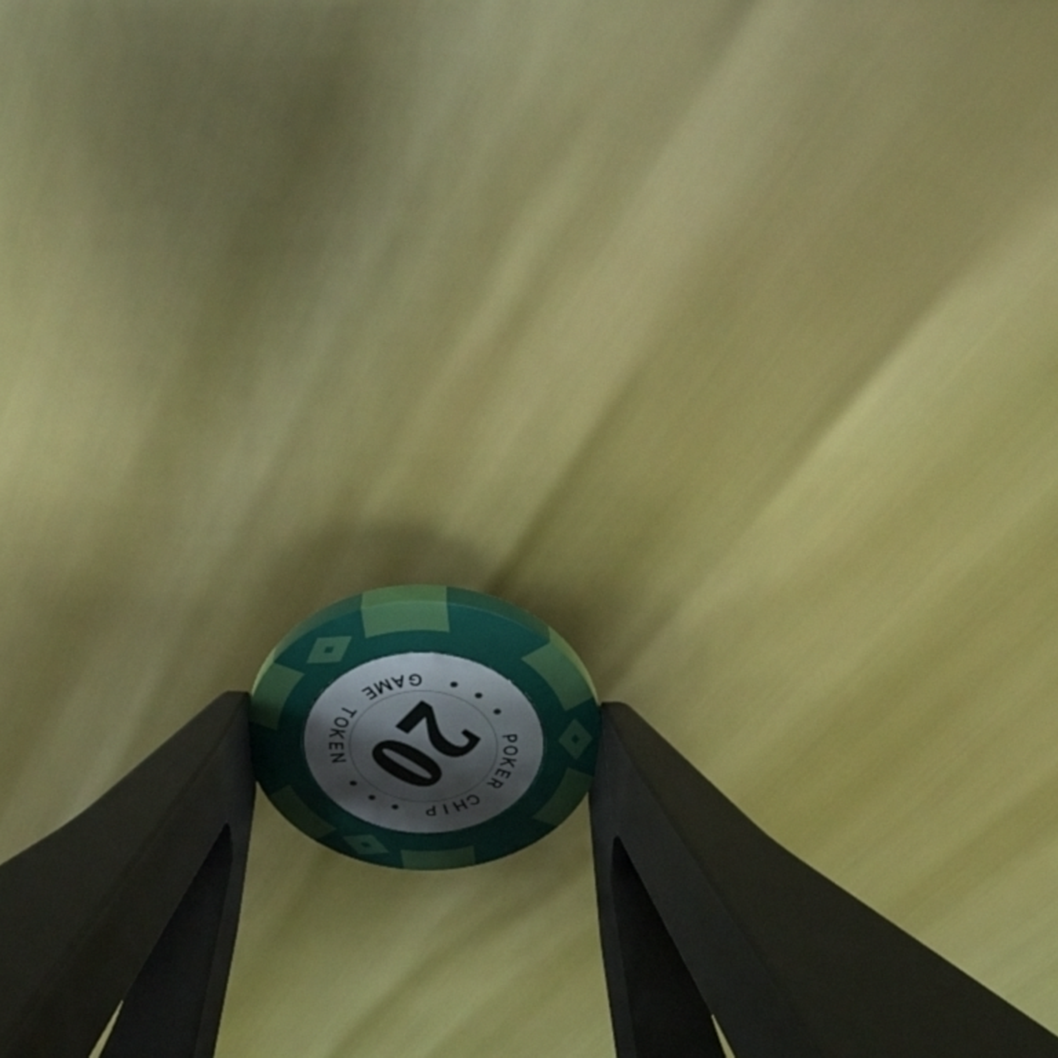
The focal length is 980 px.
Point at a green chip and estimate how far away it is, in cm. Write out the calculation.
Position in the image: (448, 739)
Edges: (247, 727), (602, 727)
Size in the image = 602 - 247 = 355 px
Physical size ≈ 3.9 cm
Depth = focal length × physical size / size in the image = 980 × 3.9 / 355 = 10.8 cm
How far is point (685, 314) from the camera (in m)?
0.12
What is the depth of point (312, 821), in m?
0.12
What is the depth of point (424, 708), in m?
0.11
